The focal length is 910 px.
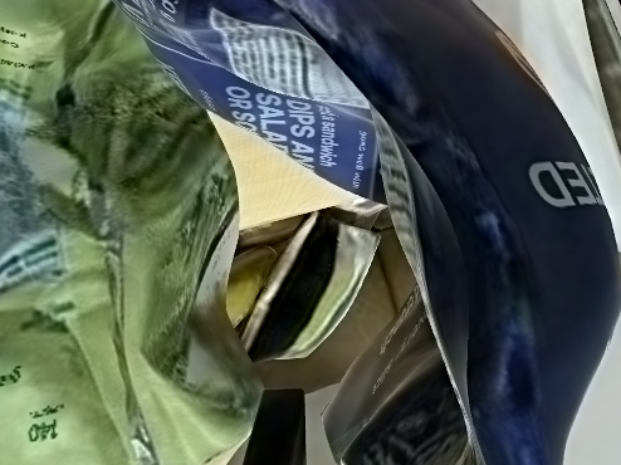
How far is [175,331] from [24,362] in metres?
0.063

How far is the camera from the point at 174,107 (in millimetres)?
443

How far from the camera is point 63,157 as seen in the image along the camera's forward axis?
0.411m

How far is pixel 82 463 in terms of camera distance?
0.400 metres

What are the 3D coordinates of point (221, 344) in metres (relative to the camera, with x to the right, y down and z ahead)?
(-0.041, 0.053, 0.427)

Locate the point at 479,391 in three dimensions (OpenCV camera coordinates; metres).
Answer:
(0.043, 0.041, 0.228)

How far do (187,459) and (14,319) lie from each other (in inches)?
3.79

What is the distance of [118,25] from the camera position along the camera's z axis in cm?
41.6

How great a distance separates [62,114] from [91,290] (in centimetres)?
8.5

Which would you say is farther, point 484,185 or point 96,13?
point 96,13

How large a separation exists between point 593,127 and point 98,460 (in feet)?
1.026

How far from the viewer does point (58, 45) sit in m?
0.394

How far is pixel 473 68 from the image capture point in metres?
0.261

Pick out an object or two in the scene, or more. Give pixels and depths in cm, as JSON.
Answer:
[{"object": "dark blue chips bag", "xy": [500, 200], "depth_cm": 23.6}]

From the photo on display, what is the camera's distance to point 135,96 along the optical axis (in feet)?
1.438

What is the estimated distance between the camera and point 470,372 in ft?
0.752
